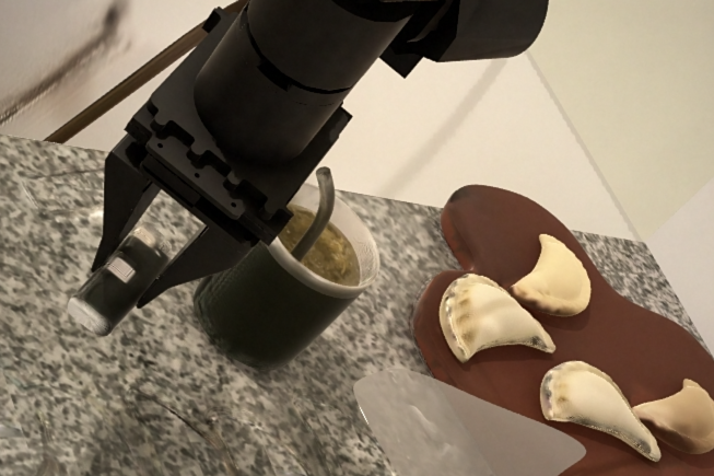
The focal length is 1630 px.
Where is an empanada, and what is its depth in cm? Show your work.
Position in the image: (671, 416)
Opposite edges: (668, 397), (699, 453)
Apparent size = √((699 − 668)² + (453 − 397)²) = 64 px
Real size ≈ 4.4 cm
Distance from the camera = focal length × real size ÷ apparent size = 1630 × 4.4 ÷ 64 = 112.1 cm
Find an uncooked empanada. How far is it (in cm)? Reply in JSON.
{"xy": [501, 320], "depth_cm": 103.6}
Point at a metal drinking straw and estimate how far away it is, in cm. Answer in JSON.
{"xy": [324, 213], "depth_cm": 83.9}
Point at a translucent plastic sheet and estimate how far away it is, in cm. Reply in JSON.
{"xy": [409, 408], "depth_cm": 97.2}
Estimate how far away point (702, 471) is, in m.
1.120
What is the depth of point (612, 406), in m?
1.055
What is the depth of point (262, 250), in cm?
87.3
